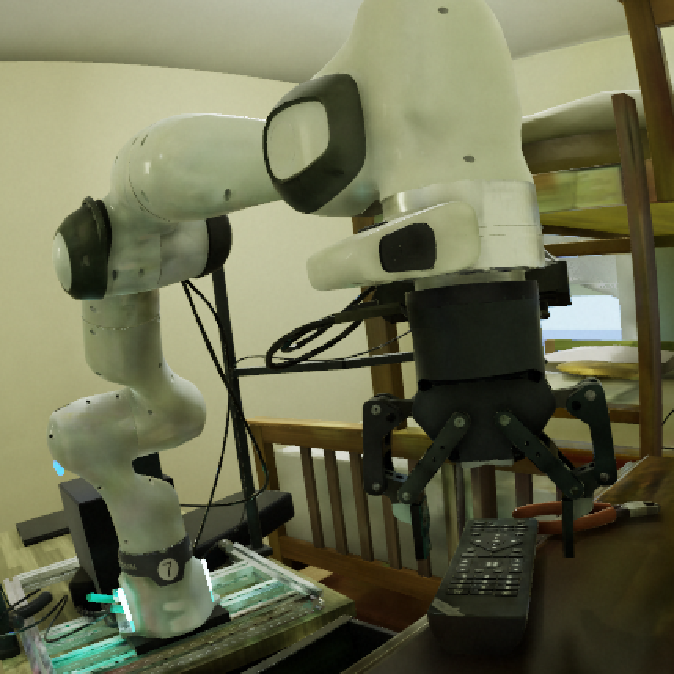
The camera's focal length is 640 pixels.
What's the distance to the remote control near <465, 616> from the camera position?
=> 30.6cm.
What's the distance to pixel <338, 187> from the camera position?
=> 38.1cm.
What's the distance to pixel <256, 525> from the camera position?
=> 130.4cm.
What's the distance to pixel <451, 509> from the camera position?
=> 144.7cm.
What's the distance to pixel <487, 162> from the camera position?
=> 32.1cm.
